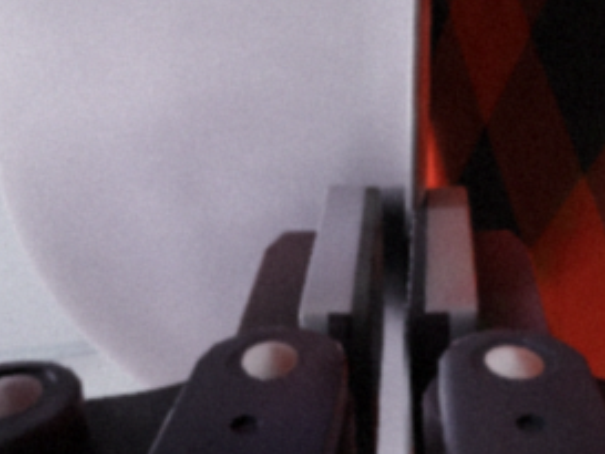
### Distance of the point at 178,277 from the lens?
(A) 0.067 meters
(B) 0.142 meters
B

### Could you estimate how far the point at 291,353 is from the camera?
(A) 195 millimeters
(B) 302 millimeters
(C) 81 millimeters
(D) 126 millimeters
C

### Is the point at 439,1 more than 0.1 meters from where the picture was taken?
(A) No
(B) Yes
B

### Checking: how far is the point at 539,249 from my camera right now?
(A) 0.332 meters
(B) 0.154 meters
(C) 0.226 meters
C

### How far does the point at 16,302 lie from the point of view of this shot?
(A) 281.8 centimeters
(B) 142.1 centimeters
B

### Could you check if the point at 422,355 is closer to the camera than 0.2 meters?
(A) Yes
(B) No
A

